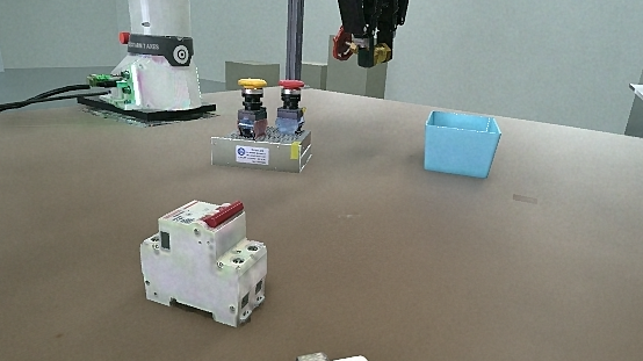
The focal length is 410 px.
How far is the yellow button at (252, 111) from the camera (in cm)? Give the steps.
Actual size ~ 8.0 cm
Edge pixels: (252, 79), (252, 136)
Apparent size = 136 - 79 = 57 px
Distance = focal length * actual size / apparent size = 410 * 8.0 / 57 = 57.5 cm
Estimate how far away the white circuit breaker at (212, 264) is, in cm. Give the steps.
Actual size ~ 8.4 cm
Edge pixels: (141, 264), (266, 264)
Apparent size = 266 - 141 = 125 px
Distance = focal length * actual size / apparent size = 410 * 8.4 / 125 = 27.6 cm
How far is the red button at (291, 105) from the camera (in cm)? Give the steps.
Actual size ~ 8.0 cm
Edge pixels: (289, 134), (293, 80)
Apparent size = sqrt((293 - 289)**2 + (134 - 80)**2) = 54 px
Distance = focal length * actual size / apparent size = 410 * 8.0 / 54 = 60.7 cm
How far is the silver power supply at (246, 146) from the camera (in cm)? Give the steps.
Actual size ~ 14.2 cm
Edge pixels: (211, 143), (309, 152)
Apparent size = sqrt((309 - 211)**2 + (152 - 143)**2) = 98 px
Distance = focal length * actual size / apparent size = 410 * 14.2 / 98 = 59.4 cm
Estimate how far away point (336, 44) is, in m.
0.554
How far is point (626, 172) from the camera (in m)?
0.698
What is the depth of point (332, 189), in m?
0.520
